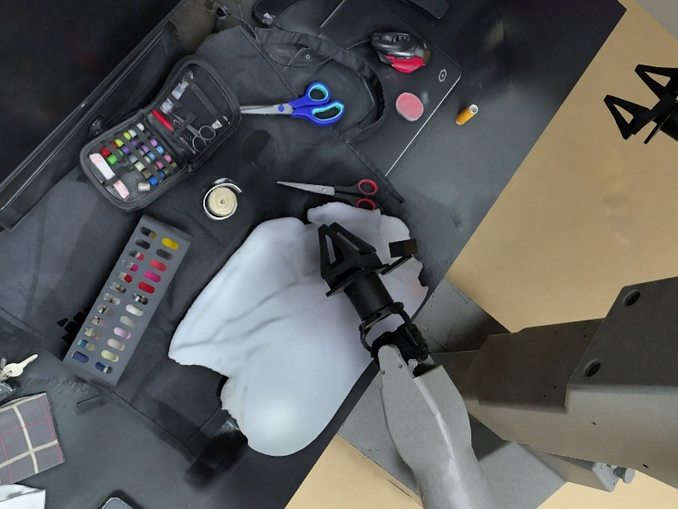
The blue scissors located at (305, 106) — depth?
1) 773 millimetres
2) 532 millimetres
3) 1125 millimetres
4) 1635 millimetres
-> 3
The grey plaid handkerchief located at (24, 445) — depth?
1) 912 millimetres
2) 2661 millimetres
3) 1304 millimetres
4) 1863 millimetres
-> 1
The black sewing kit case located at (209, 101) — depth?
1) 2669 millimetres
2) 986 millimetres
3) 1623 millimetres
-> 2
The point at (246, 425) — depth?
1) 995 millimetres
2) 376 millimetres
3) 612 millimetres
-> 1
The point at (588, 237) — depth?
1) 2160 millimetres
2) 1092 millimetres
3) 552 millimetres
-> 1
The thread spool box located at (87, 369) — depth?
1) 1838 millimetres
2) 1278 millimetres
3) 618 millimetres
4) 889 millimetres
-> 4
